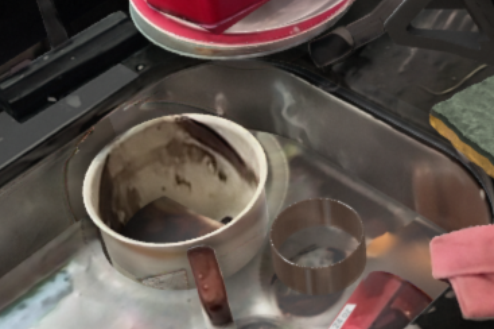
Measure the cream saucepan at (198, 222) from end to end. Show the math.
Actual size ≈ 15.7 cm
Edges: (83, 186), (262, 243)
Size in the image = √((262 - 83)² + (243 - 186)²) = 188 px
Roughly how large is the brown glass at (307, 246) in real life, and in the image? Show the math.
Actual size ≈ 7.6 cm
Edges: (270, 246), (366, 246)
Size in the image = 366 - 270 = 96 px
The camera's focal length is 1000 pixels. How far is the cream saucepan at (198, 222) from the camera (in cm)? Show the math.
Distance = focal length · actual size / size in the image = 1000 · 15.7 / 188 = 83.5 cm
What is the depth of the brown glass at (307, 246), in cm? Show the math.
Distance = focal length · actual size / size in the image = 1000 · 7.6 / 96 = 79.2 cm
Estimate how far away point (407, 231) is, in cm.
83.3
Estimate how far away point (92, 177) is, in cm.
84.3
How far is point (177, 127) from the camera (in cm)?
88.4
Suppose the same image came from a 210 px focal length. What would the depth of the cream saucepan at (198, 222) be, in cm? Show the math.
Distance = focal length · actual size / size in the image = 210 · 15.7 / 188 = 17.5 cm
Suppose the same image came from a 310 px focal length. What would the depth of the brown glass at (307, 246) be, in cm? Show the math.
Distance = focal length · actual size / size in the image = 310 · 7.6 / 96 = 24.5 cm
